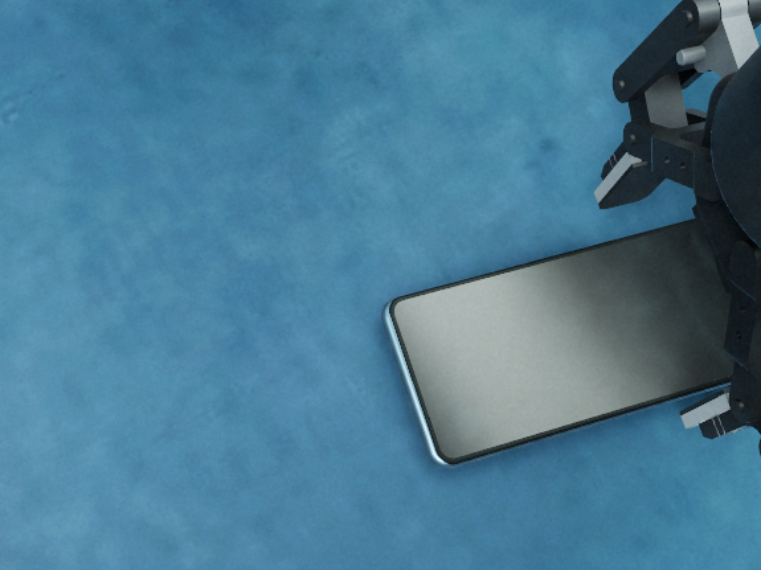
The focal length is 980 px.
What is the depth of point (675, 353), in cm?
40.2
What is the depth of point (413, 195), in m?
0.42
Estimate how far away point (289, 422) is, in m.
0.39
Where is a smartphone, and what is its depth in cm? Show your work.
Location: (508, 339)
Edges: (542, 259), (592, 425)
Span in pixels = sqrt((592 - 542)**2 + (425 - 259)**2) = 173 px
Real span ~ 7.2 cm
Depth = focal length * real span / span in pixels = 980 * 7.2 / 173 = 40.8 cm
